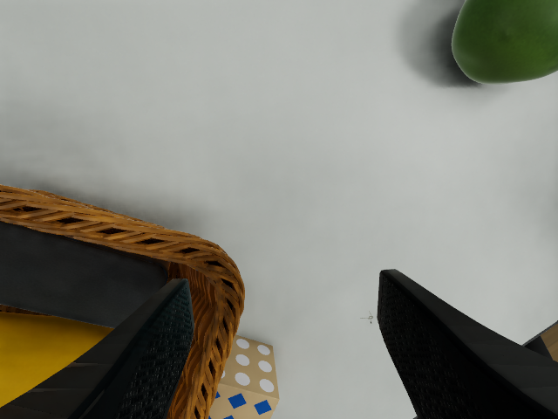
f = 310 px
### I'd like the distance from the camera to point 179,148. (Unit: cm) Return JSON.
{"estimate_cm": 21.3}

### What margin of depth does point 339,402 have over point 142,172 (cm)? Return JSON.
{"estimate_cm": 7.4}

### Pick the nearer of point 173,138 and point 173,366. Return JSON.
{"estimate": "point 173,366"}

### What's the distance from my viewpoint to point 117,262 (cm)? Return JSON.
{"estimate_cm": 18.2}

### In this picture, how far from the camera is point 8,375 (cm)? Return JSON.
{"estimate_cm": 16.6}

